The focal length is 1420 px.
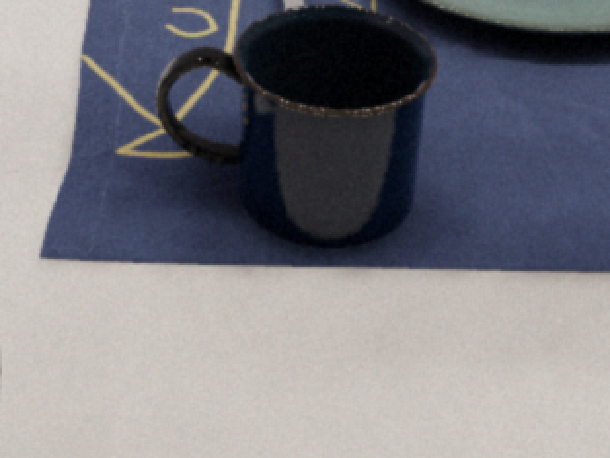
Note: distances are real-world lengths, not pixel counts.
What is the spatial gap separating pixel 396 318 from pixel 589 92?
0.22m

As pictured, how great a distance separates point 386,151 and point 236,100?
0.15 m

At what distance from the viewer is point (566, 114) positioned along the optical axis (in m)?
0.76

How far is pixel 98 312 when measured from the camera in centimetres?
61.9

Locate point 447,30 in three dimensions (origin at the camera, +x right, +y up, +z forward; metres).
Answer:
(0.083, 0.116, 0.823)

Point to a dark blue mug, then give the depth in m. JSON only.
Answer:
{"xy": [305, 151], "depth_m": 0.625}

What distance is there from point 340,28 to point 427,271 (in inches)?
4.94

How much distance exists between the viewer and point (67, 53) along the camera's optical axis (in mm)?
783

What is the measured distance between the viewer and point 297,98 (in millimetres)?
701

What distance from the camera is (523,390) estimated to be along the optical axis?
594 millimetres

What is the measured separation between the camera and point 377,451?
22.19 inches

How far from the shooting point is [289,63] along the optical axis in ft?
2.25

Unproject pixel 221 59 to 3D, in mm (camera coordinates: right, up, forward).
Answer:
(-38, 77, 640)

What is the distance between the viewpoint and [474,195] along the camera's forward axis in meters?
0.70
